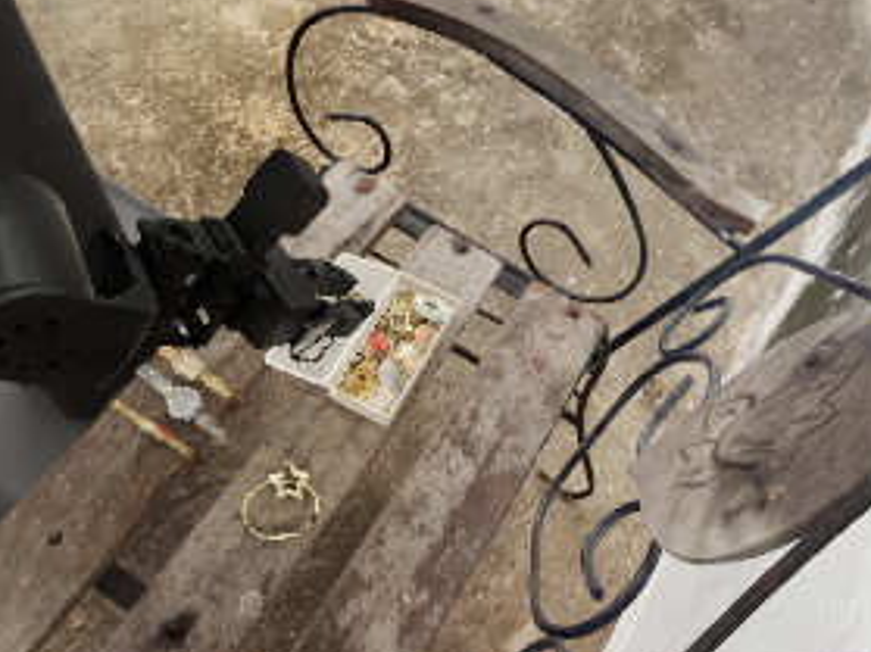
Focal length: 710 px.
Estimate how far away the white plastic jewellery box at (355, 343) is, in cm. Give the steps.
Physical size ≈ 14.3 cm
Edges: (327, 390), (397, 275)
Size in the image = √((397 − 327)² + (390 − 275)²) = 135 px
Depth = focal length × physical size / size in the image = 710 × 14.3 / 135 = 75.2 cm
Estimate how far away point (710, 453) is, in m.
0.406
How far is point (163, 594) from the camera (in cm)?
61.1
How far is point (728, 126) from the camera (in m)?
1.589
